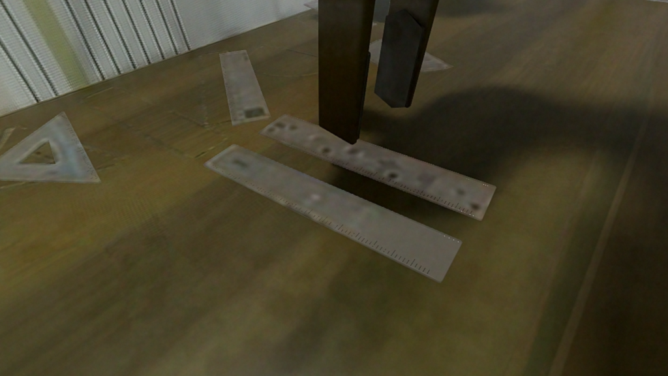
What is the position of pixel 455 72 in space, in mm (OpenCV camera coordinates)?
(111, -105, 333)

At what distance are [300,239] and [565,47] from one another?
1.158 feet

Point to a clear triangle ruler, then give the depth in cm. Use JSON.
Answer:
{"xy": [67, 151], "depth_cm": 25.1}

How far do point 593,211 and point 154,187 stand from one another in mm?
245

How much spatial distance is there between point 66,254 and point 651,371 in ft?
0.827

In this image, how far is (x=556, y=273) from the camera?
16.2 centimetres

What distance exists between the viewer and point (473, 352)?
13.7 cm

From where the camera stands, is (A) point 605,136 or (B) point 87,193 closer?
(B) point 87,193

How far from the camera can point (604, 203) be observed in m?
0.195

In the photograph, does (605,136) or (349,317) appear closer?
(349,317)

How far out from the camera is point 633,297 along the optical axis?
151mm

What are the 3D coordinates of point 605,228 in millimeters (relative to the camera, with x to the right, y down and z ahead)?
(134, 20, 181)

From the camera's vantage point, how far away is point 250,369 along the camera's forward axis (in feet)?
0.443

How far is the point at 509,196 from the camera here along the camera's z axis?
0.202 metres

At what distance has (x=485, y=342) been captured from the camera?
0.139 m

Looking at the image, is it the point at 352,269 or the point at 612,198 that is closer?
the point at 352,269

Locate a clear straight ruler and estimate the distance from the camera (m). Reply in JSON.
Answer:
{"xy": [239, 65], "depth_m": 0.360}

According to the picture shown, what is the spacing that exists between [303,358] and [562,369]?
0.093 meters

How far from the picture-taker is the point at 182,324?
0.492ft
